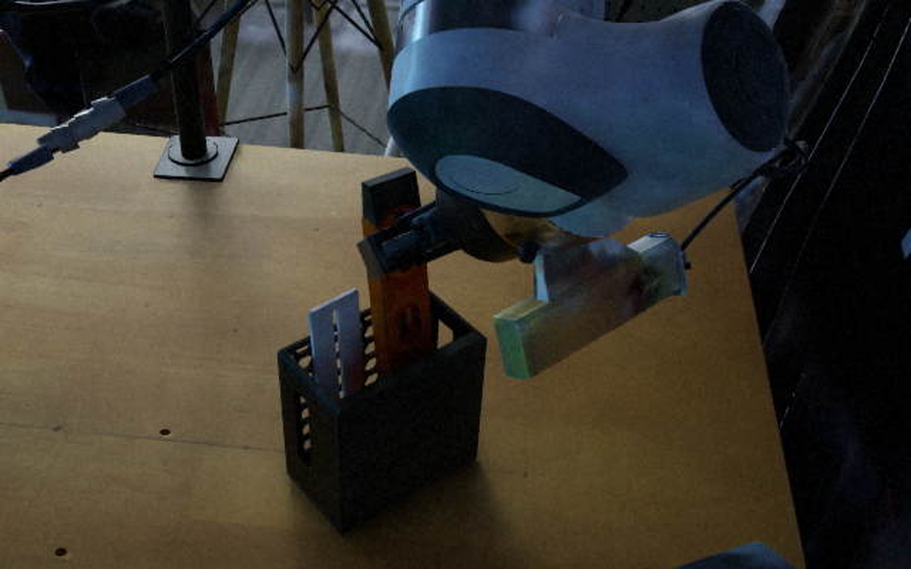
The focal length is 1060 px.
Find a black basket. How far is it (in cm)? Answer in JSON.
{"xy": [359, 470], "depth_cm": 77.7}
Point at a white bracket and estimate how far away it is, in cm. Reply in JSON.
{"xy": [323, 362], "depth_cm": 77.7}
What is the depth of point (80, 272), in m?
1.039
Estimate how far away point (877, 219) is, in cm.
112.7
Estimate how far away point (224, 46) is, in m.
2.284
